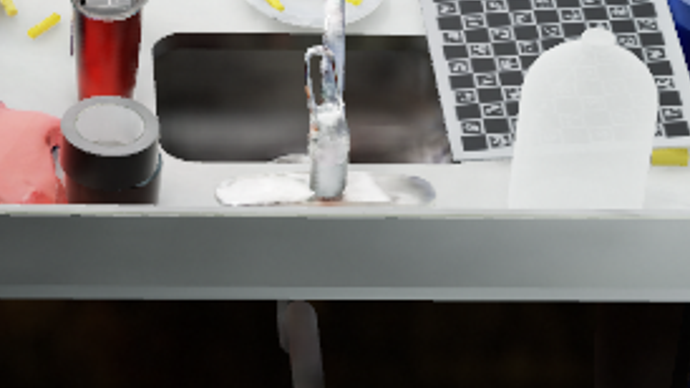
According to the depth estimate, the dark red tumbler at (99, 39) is 4.25 m from the camera.
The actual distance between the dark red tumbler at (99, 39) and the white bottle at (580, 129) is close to 0.59 m.
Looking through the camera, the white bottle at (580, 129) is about 4.07 m away.
